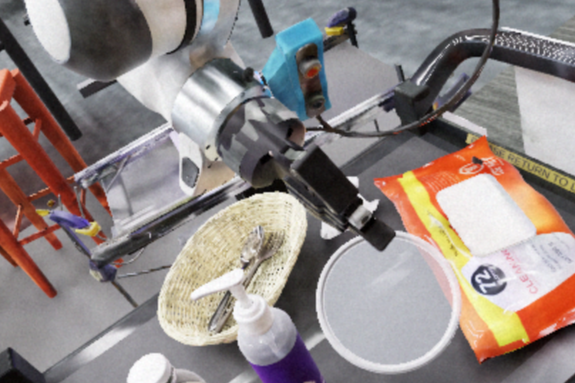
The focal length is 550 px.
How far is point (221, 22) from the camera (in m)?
0.487
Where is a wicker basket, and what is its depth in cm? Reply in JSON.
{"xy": [301, 225], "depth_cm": 65.1}
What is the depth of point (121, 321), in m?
0.717
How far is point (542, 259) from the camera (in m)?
0.520
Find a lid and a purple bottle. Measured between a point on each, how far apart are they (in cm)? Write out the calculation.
Lid: at (377, 329), depth ≈ 45.7 cm
Purple bottle: at (283, 366), depth ≈ 43.8 cm
Offset across the image ≈ 8.2 cm
Depth offset = 45.7 - 43.8 = 1.9 cm
Straight-line distance = √(offset across the image² + depth offset²) = √(8.2² + 1.9²) = 8.4 cm
